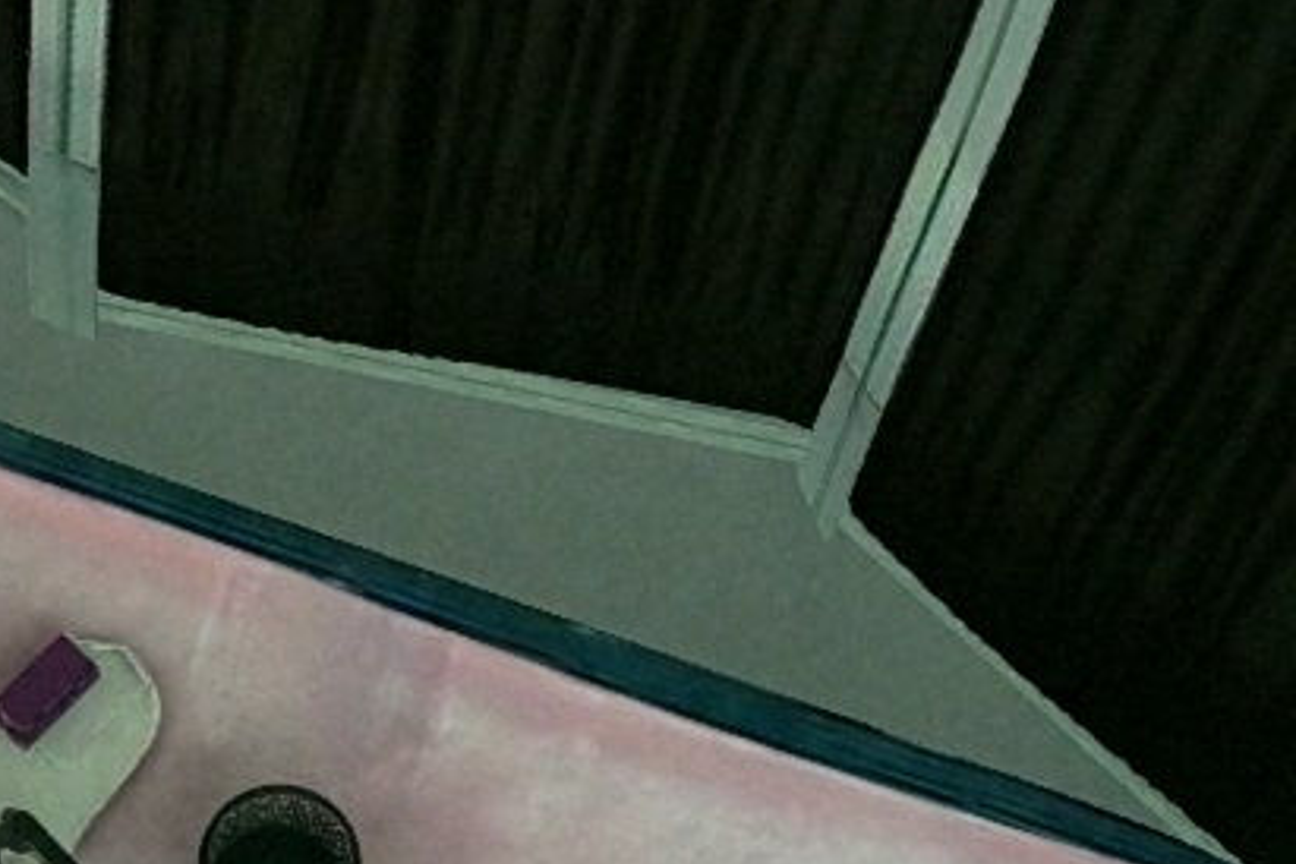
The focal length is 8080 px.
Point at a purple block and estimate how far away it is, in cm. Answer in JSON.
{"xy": [29, 695], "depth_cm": 456.7}
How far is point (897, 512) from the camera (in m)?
5.179
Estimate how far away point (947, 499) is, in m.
5.062
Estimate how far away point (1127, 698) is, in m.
5.112
